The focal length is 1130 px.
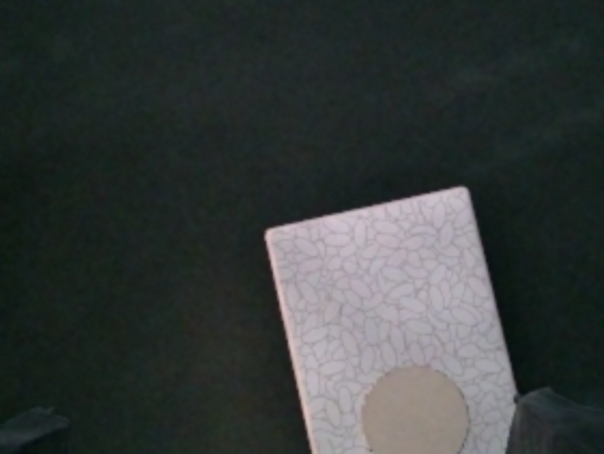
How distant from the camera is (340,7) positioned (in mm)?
205

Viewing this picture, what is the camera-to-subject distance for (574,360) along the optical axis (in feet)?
0.646

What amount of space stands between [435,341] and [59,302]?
0.068m

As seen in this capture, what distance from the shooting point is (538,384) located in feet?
0.645

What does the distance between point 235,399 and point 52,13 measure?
7.7 cm

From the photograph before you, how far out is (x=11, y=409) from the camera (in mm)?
198

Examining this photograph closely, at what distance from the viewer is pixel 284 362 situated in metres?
0.198

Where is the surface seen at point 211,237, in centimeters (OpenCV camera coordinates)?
(-1.6, 0.2, 20.0)

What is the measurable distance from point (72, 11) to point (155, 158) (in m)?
0.031

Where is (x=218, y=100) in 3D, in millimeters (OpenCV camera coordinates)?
(-15, -23, 203)

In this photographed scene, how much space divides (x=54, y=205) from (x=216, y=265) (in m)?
0.031

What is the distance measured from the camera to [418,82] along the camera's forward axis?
203 millimetres

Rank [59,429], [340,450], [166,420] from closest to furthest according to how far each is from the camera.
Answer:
[59,429] → [340,450] → [166,420]

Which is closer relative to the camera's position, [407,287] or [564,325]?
[407,287]

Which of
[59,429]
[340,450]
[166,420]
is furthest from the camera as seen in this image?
[166,420]

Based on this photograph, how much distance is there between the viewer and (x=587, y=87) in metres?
0.202

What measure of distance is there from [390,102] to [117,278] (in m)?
0.058

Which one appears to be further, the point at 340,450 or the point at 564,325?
the point at 564,325

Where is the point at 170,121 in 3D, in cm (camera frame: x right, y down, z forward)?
(-2.4, -1.9, 20.3)

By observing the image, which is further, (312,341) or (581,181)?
(581,181)

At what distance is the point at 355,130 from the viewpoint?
20.2 centimetres

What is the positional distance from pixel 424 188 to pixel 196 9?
53 mm

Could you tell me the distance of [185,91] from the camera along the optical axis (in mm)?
203
